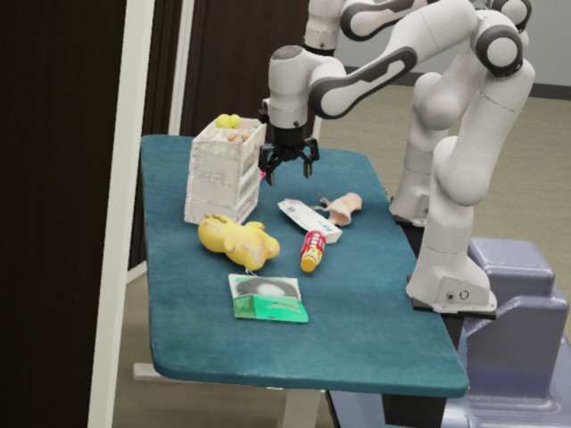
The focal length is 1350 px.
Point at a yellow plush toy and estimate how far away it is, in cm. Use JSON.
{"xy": [247, 251], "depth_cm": 329.1}
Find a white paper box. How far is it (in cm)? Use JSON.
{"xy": [305, 217], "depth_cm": 359.3}
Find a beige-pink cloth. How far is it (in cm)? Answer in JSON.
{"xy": [343, 203], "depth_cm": 370.1}
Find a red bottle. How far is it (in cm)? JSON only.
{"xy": [312, 240], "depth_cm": 341.1}
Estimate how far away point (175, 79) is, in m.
4.634
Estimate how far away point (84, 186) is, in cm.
217.2
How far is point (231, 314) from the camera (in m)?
3.108
